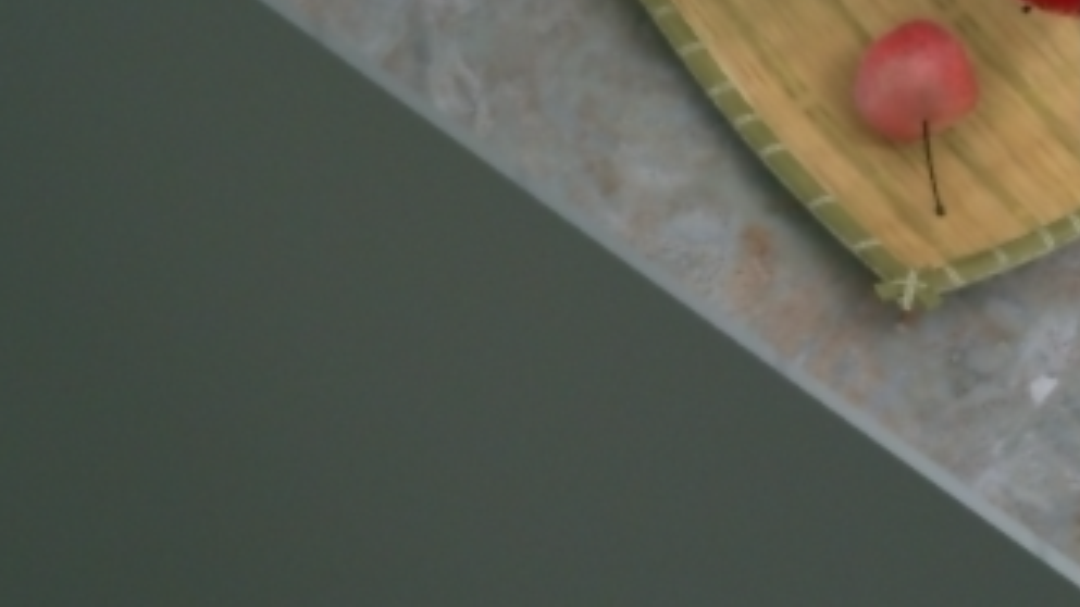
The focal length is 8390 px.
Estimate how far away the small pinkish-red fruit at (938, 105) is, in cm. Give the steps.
True span ~ 3.6 cm
Edges: (894, 139), (975, 78)
Span in pixels = sqrt((975 - 894)**2 + (139 - 78)**2) = 101 px
Distance from the camera = focal length * true span / span in pixels = 8390 * 3.6 / 101 = 299.0 cm
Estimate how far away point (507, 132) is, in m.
3.048
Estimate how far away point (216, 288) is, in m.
2.092
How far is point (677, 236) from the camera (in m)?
3.026
